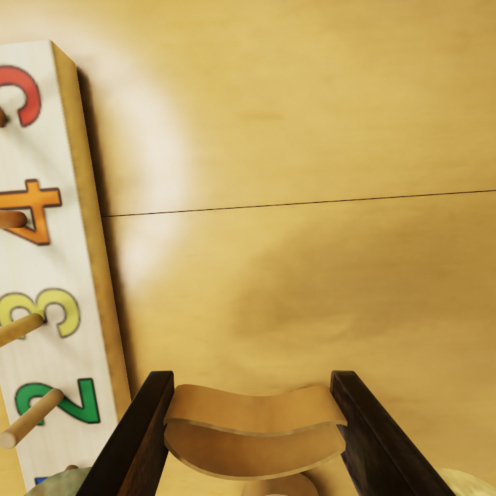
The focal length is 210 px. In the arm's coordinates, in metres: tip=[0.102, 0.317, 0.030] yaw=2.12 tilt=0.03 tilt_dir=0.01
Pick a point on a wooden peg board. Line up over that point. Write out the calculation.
Wooden peg board: at (61, 389)
Spot straight below the gripper: (248, 334)
Error right in the image ≈ -0.087 m
Error up in the image ≈ -0.020 m
Image right, in the arm's axes = (cos(yaw), sin(yaw)) = (cos(2.12), sin(2.12)) = (-0.522, 0.853)
Image up, in the arm's axes = (-sin(yaw), cos(yaw)) = (-0.853, -0.522)
Move = error right · image right + error up · image up = -0.087 · (-0.522, 0.853) + (-0.020) · (-0.853, -0.522) = (0.062, -0.064) m
New position = tip + move = (0.102, 0.317) + (0.062, -0.064) = (0.164, 0.253) m
Distance to move = √(0.062² + (-0.064)²) = 0.089 m
Lined up before moving (within 0.02 m)? 0.089 ≥ 0.02, so no
